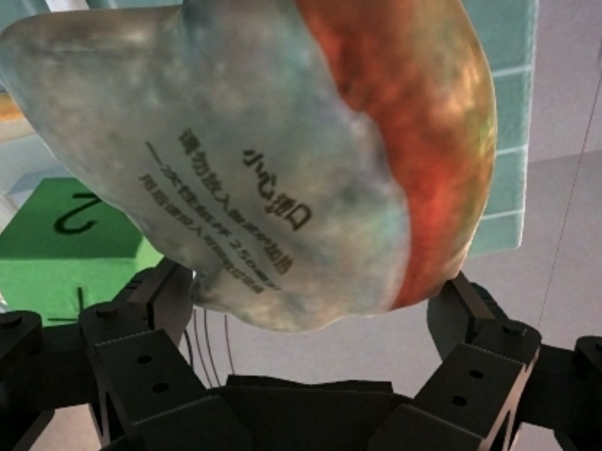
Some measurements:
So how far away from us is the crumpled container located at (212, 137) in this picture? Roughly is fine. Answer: 10 cm
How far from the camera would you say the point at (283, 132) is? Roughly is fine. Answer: 10 cm
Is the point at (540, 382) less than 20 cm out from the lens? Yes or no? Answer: yes
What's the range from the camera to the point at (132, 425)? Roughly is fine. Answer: 7 cm
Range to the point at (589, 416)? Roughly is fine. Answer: 10 cm
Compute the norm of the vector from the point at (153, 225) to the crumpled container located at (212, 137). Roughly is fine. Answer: 3 cm
